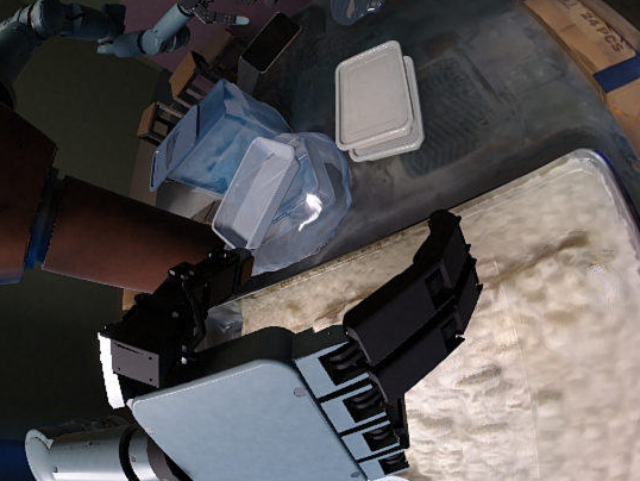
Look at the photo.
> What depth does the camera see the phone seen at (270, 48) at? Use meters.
0.623 meters.
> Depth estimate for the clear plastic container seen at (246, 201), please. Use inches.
18.2 inches.
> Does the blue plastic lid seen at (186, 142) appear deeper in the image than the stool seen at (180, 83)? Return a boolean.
False
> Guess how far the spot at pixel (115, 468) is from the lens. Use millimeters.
124 millimeters.
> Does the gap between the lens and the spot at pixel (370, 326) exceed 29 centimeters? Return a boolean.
False
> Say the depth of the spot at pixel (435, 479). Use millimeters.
225 millimeters.
